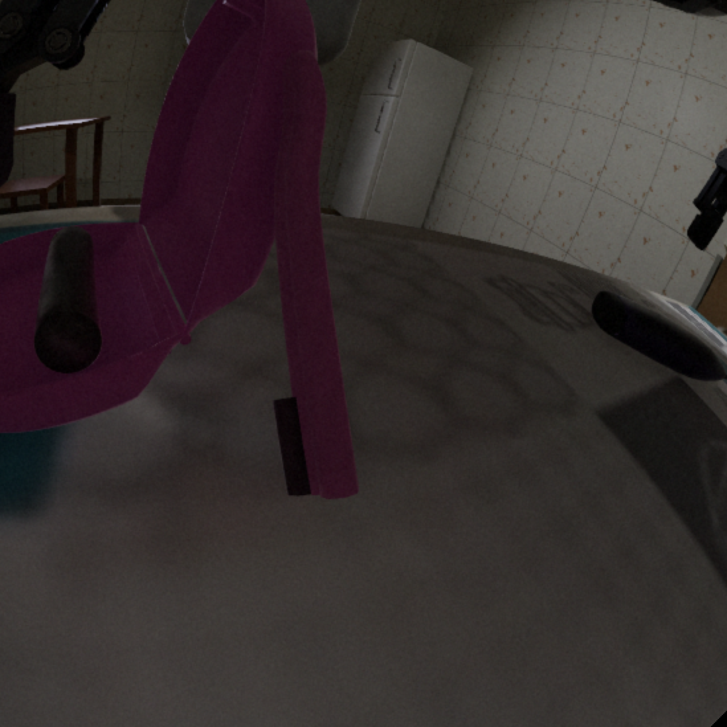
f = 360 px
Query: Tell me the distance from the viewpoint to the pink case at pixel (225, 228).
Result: roughly 4.3 centimetres
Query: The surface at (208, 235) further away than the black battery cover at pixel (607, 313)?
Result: no
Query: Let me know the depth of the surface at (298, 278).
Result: roughly 3.7 centimetres
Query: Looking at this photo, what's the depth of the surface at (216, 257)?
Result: roughly 4.5 centimetres
